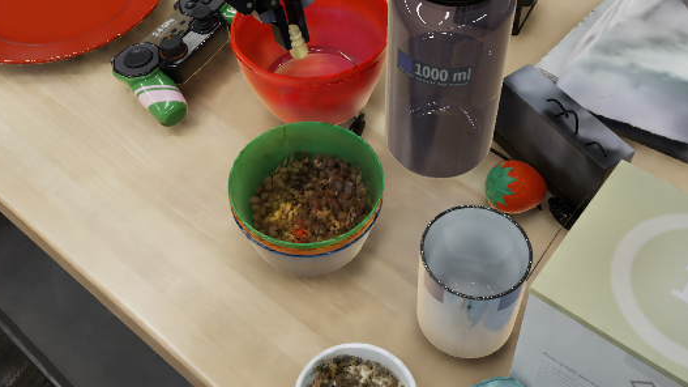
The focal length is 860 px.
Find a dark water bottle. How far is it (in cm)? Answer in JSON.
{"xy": [465, 85], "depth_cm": 62.7}
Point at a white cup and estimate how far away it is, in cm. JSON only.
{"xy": [456, 260], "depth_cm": 63.6}
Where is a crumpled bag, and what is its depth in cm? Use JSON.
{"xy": [661, 83], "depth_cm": 71.5}
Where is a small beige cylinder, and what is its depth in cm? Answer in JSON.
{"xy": [297, 41], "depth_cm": 64.3}
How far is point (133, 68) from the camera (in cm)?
77.1
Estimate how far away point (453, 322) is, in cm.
57.6
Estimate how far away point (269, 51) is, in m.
0.807
